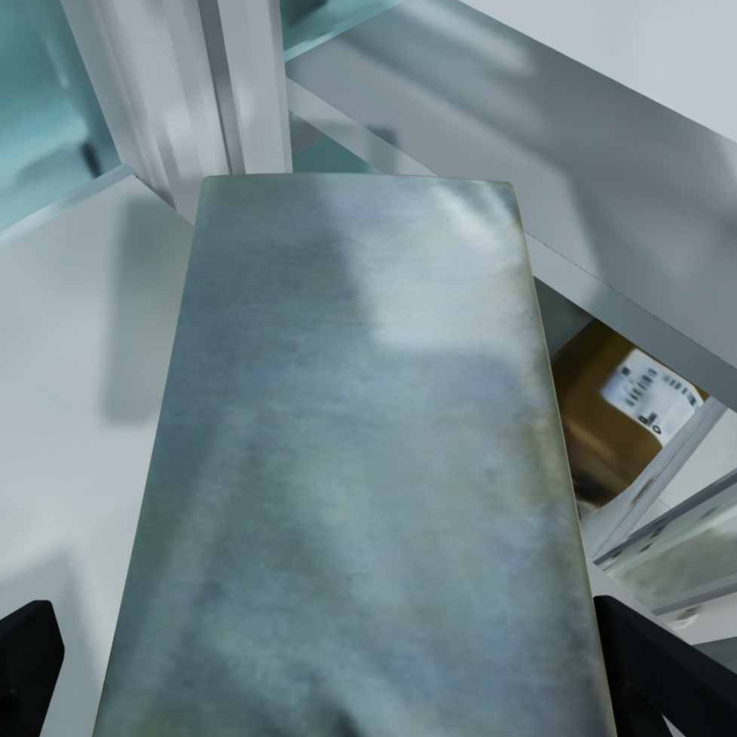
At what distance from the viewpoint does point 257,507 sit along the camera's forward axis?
0.11 meters

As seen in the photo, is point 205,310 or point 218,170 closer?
point 205,310

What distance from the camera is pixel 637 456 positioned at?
21.42 inches

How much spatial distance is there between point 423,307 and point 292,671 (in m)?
0.08

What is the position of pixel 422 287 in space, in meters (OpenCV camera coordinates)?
(0.013, -0.019, 0.136)

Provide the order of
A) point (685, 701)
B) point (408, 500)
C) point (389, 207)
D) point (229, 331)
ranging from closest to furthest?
point (685, 701) → point (408, 500) → point (229, 331) → point (389, 207)

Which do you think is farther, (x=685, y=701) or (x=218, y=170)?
(x=218, y=170)

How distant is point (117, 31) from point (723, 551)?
13.90 inches

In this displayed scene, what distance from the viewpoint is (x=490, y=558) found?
0.337ft

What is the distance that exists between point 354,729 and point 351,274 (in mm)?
94

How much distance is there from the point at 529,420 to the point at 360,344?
0.04 meters

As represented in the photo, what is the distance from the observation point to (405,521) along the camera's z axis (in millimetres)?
106

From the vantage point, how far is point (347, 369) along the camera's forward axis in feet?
0.41

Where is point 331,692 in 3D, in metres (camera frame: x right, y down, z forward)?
(-0.006, 0.053, 0.090)

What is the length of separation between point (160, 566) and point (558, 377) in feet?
1.77

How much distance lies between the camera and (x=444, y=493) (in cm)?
10.9

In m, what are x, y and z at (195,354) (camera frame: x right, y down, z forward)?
(-0.038, -0.003, 0.125)

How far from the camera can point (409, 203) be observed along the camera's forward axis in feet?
0.49

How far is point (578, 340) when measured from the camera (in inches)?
24.19

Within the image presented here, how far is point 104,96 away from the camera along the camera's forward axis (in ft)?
0.94

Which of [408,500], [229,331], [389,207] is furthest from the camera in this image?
[389,207]
